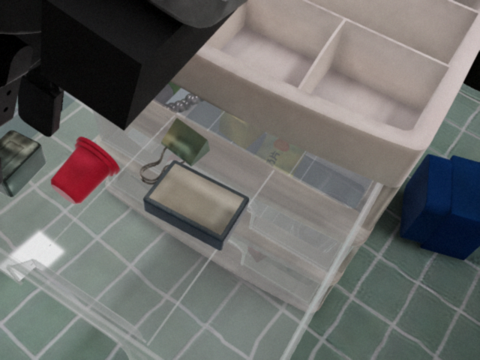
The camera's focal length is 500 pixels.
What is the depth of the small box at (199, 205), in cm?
28.8
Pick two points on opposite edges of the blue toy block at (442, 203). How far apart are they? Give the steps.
True size ≈ 8.4 cm
Edge pixels: (438, 253), (447, 159)
Size in the image = sqrt((447 - 438)^2 + (253 - 159)^2) = 94 px
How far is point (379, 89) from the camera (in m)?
0.28
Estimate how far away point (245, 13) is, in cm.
29.0
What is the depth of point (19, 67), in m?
0.18
